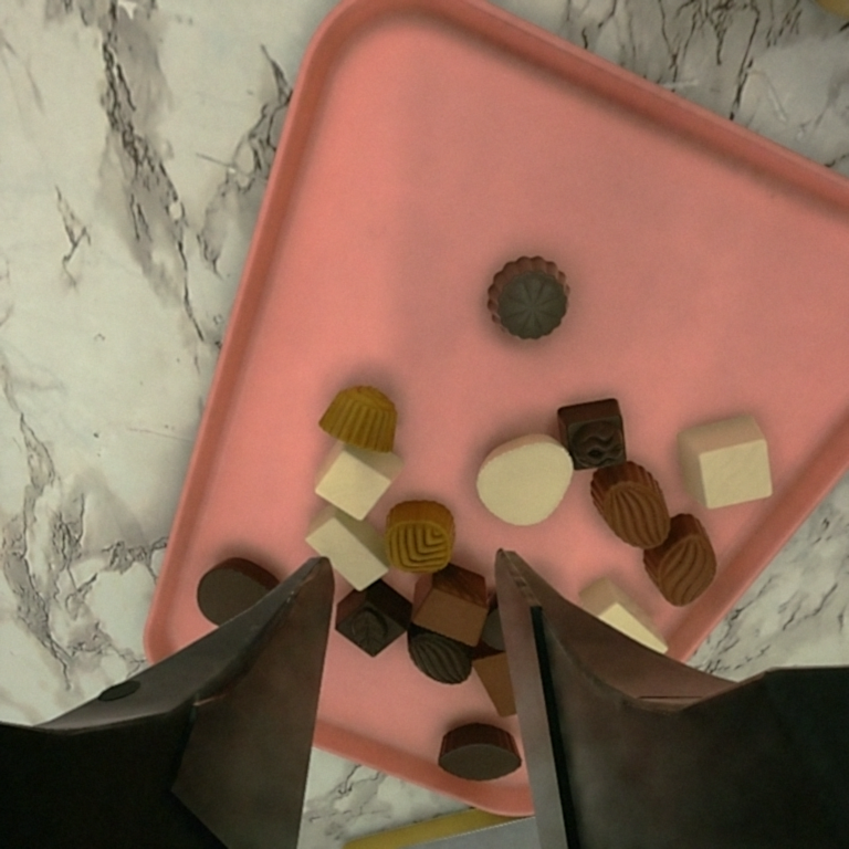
Would the tool's pointing direction hit within 3 centimeters of the white oval chocolate at <512, 491>?
no
How far to the side of the end effector does the white square chocolate at <736, 471> lie?
11.4 centimeters right
The dark round chocolate at <517, 299>: left or right of the hand?
right
